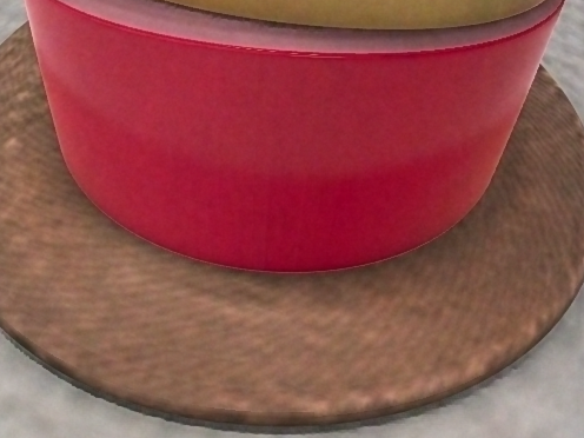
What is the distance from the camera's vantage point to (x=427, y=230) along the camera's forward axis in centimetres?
11.0

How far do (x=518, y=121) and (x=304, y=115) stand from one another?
0.269 ft

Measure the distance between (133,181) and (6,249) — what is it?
31mm

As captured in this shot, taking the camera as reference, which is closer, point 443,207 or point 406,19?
point 406,19

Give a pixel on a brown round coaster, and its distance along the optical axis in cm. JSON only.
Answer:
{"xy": [473, 306], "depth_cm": 10.6}

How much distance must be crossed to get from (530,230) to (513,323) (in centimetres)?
2.4

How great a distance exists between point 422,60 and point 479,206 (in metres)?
0.05

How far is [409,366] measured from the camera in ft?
0.32

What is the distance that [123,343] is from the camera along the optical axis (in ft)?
0.32

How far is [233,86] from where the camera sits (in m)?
0.08

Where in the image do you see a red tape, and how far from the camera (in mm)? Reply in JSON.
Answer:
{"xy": [207, 115], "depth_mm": 82}

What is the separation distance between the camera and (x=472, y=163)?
0.10 m

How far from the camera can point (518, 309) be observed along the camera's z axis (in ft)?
0.35

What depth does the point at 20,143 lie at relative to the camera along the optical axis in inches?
4.96

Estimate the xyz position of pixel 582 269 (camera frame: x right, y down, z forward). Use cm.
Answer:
(5.8, 0.9, 11.4)

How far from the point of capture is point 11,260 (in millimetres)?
106

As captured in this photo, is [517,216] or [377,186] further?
[517,216]

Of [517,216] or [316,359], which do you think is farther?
[517,216]

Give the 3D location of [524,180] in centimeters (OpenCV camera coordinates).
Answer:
(5.1, -0.9, 12.9)
